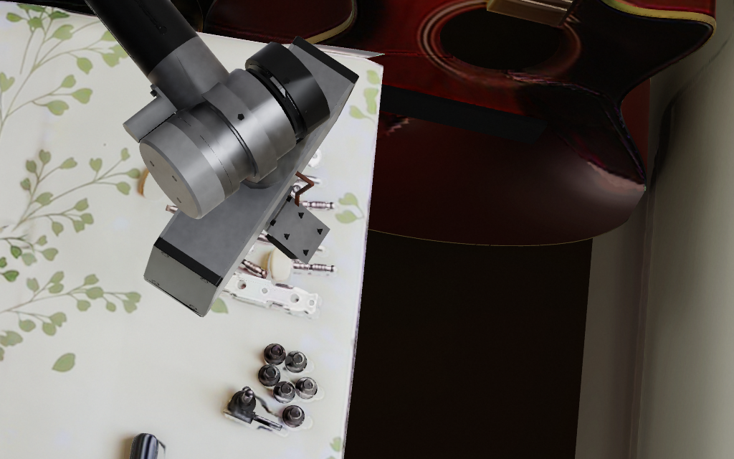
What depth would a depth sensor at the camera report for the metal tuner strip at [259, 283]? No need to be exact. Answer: 6 feet
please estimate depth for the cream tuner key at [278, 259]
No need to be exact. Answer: 6 feet
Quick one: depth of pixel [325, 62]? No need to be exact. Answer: 5 feet
